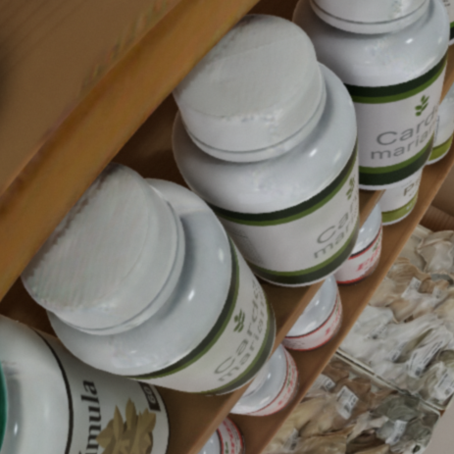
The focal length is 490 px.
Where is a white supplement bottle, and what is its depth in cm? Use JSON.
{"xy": [147, 249], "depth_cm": 11.1}
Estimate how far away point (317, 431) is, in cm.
72.6
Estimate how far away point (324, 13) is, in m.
0.15
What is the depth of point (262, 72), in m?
0.13
